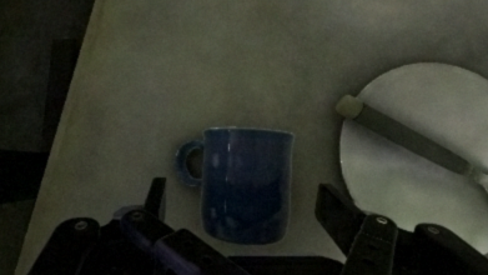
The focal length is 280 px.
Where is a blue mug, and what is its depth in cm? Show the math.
Position in the image: (235, 203)
Endpoints: (229, 242), (235, 127)
Span in pixels = √((235 − 229)² + (242 − 127)²) = 115 px
Physical span ≈ 6.5 cm
Depth = focal length × physical span / span in pixels = 280 × 6.5 / 115 = 15.8 cm
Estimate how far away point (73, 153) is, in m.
0.226
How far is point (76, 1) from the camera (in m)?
0.743
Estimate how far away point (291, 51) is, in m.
0.232
